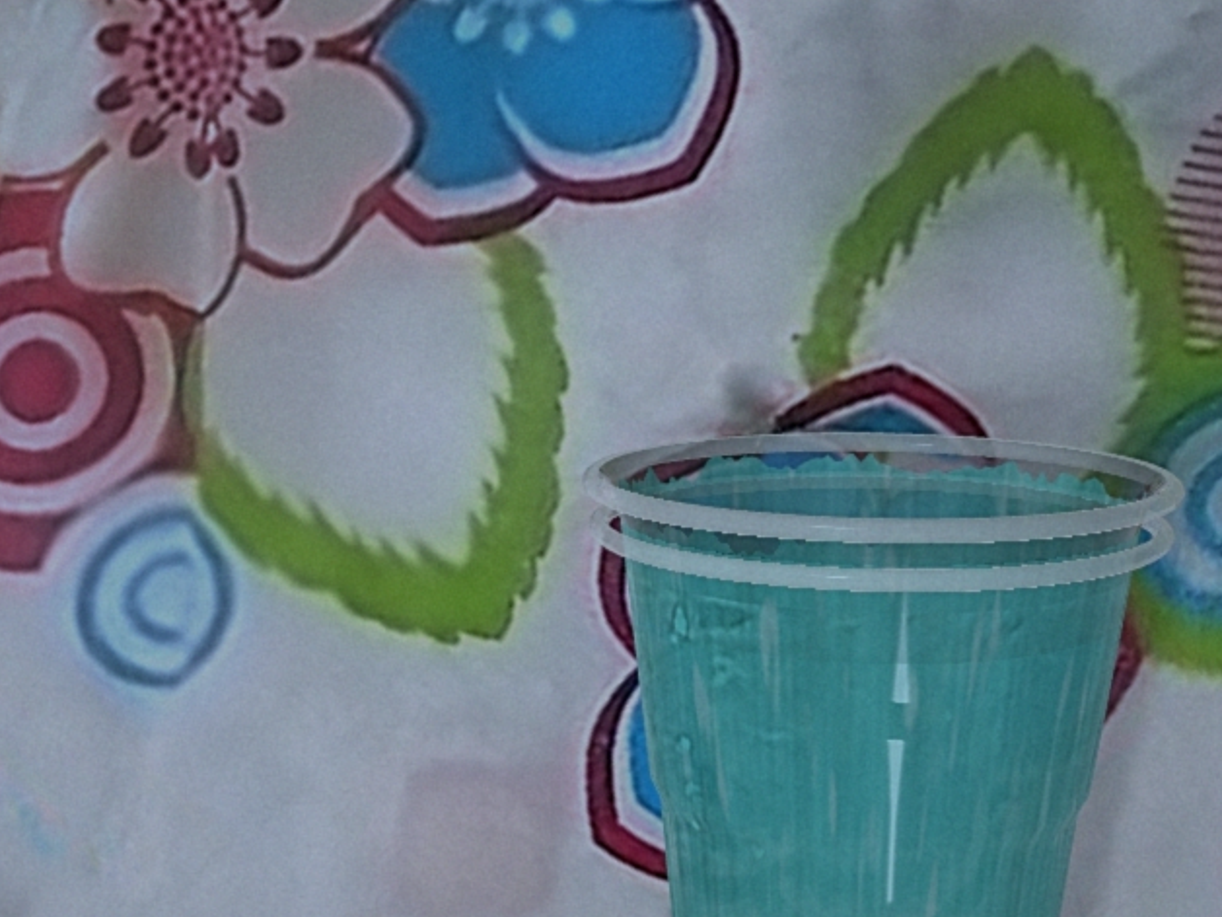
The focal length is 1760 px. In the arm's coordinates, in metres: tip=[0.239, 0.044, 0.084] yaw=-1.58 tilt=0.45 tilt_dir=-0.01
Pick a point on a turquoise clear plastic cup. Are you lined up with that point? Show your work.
Turquoise clear plastic cup: at (925, 859)
Spot straight below the gripper: (633, 424)
Gap right in the image ≈ 0.038 m
Gap up in the image ≈ -0.056 m
Image right, in the arm's axes = (cos(yaw), sin(yaw)) = (cos(-1.58), sin(-1.58)) = (-0.009, -1.000)
Image up, in the arm's axes = (-sin(yaw), cos(yaw)) = (1.000, -0.009)
Move = gap right × image right + gap up × image up = 0.038 × (-0.009, -1.000) + (-0.056) × (1.000, -0.009) = (-0.056, -0.037) m
Target = tip + move = (0.239, 0.044) + (-0.056, -0.037) = (0.183, 0.007) m
Length of the move = √((-0.056)² + (-0.037)²) = 0.067 m
Lined up (within 0.02 m)? 0.067 ≥ 0.02, so no
